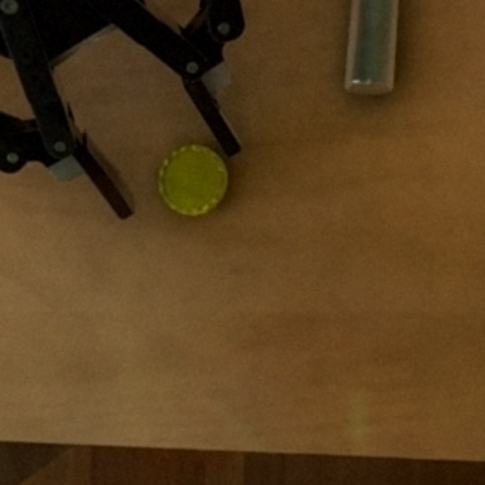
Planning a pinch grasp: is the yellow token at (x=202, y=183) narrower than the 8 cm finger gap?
Yep
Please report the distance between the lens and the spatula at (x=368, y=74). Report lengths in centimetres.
I'd say 32.5 cm.
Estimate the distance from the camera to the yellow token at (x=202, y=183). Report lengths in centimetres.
Somewhere near 35.3 cm.
